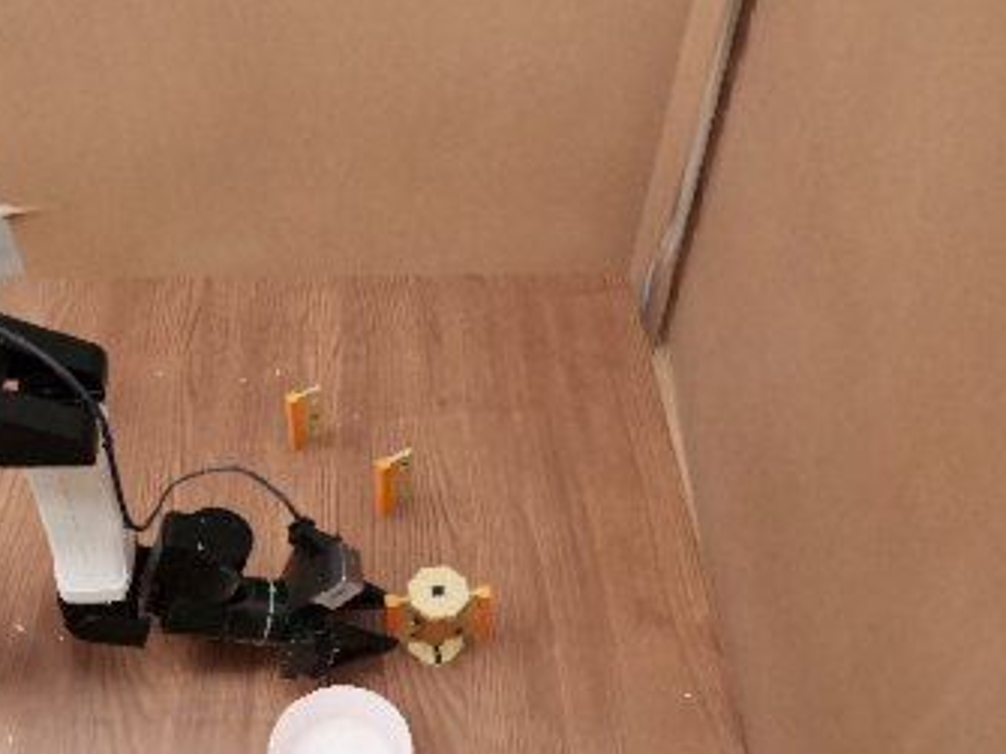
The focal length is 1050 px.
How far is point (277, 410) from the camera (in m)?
1.19
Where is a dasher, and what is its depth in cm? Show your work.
Position in the image: (439, 611)
Opposite edges: (385, 617), (488, 617)
Size in the image = 488 − 385 = 103 px
True size ≈ 9.6 cm
Distance = focal length × true size ÷ size in the image = 1050 × 9.6 ÷ 103 = 97.9 cm
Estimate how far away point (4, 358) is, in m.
0.70
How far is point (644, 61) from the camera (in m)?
1.13
